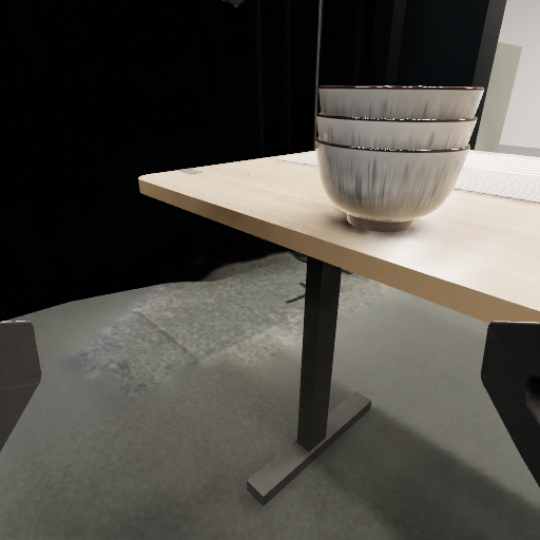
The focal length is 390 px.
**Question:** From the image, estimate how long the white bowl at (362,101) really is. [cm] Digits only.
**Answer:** 10.5

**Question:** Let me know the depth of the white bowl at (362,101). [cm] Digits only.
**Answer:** 25.6

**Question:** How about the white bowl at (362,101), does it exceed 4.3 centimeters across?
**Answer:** Nope

